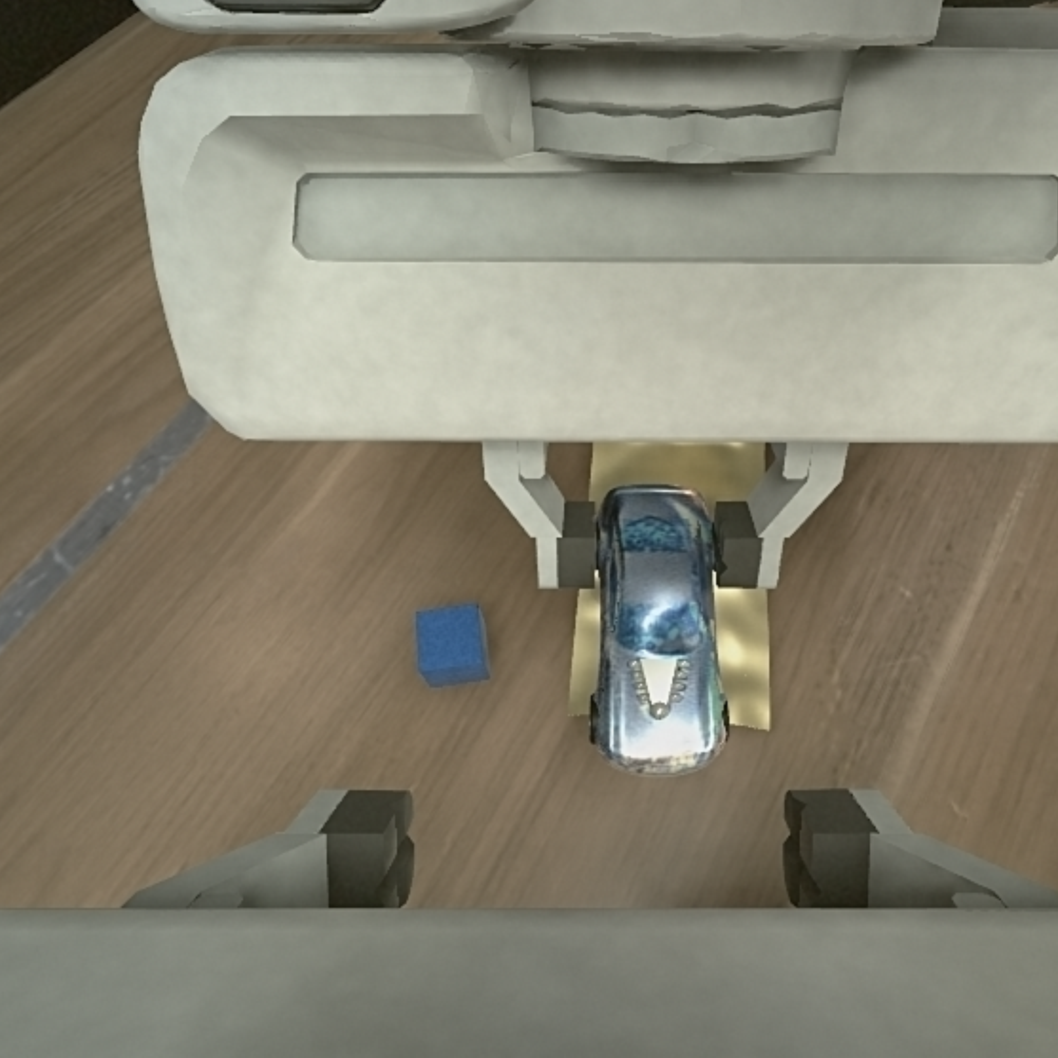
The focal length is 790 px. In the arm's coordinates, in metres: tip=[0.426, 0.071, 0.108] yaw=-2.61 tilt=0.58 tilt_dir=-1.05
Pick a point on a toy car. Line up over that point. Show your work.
Toy car: at (641, 587)
Going straight down, the gripper lands at: (598, 878)
Offset right in the picture ≈ 0.010 m
Offset up in the picture ≈ 0.059 m
Picture right, in the arm's axes = (cos(yaw), sin(yaw)) = (cos(-2.61), sin(-2.61)) = (-0.862, -0.507)
Picture up, in the arm's axes = (-sin(yaw), cos(yaw)) = (0.507, -0.862)
Move = offset right * picture right + offset up * picture up = 0.010 * (-0.862, -0.507) + 0.059 * (0.507, -0.862) = (0.021, -0.056) m
New position = tip + move = (0.426, 0.071) + (0.021, -0.056) = (0.447, 0.015) m
Length of the move = sqrt(0.021^2 + (-0.056)^2) = 0.060 m
Already lined up (within 0.02 m)? 0.060 >= 0.02, so no
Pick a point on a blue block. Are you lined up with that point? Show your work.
Blue block: at (460, 661)
Going straight down, the gripper lands at: (598, 878)
Offset right in the picture ≈ -0.053 m
Offset up in the picture ≈ 0.075 m
Picture right, in the arm's axes = (cos(yaw), sin(yaw)) = (cos(-2.61), sin(-2.61)) = (-0.862, -0.507)
Picture up, in the arm's axes = (-sin(yaw), cos(yaw)) = (0.507, -0.862)
Move = offset right * picture right + offset up * picture up = -0.053 * (-0.862, -0.507) + 0.075 * (0.507, -0.862) = (0.084, -0.038) m
New position = tip + move = (0.426, 0.071) + (0.084, -0.038) = (0.510, 0.033) m
Length of the move = sqrt(0.084^2 + (-0.038)^2) = 0.092 m
Lined up (within 0.02 m)? 0.092 >= 0.02, so no
